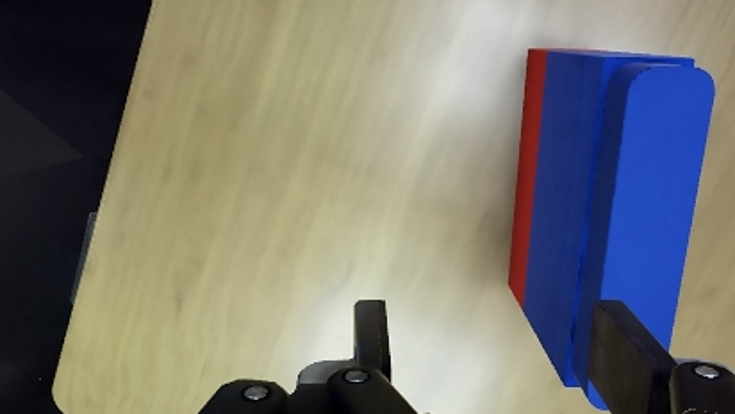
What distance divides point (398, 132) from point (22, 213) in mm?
1022

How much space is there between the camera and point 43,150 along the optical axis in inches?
44.90

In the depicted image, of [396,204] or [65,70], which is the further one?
[65,70]

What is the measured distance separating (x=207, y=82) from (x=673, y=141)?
0.224m

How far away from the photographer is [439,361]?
0.384m

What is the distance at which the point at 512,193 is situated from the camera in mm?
359

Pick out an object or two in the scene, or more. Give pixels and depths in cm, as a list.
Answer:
- red building block [530, 91]: 33.2 cm
- blue building block [619, 266]: 22.7 cm

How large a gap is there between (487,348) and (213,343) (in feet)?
0.522

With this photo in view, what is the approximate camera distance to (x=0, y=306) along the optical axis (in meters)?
1.209

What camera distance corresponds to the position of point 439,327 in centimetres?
37.8

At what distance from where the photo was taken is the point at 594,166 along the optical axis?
240 millimetres

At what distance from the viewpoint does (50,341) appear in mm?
1227

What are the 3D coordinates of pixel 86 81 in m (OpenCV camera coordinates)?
(-0.456, -0.201, 1.113)

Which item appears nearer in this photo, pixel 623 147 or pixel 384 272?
pixel 623 147

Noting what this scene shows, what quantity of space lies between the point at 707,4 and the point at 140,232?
0.313 metres

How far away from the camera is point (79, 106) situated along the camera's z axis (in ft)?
3.683

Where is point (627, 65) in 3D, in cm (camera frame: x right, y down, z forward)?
(8.8, -4.7, 22.9)

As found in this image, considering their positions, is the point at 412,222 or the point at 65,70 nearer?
the point at 412,222
